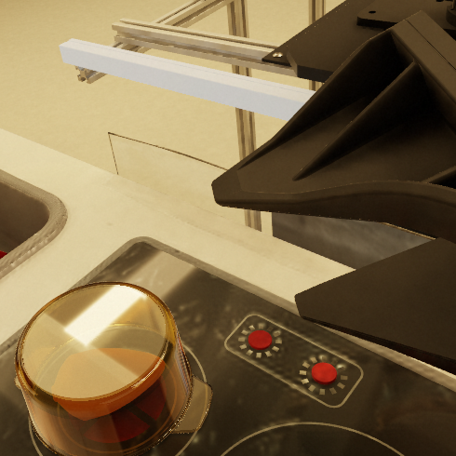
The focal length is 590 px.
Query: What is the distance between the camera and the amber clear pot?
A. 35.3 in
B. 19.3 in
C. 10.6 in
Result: C
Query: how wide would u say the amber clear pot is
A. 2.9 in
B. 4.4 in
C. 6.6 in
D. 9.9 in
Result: A
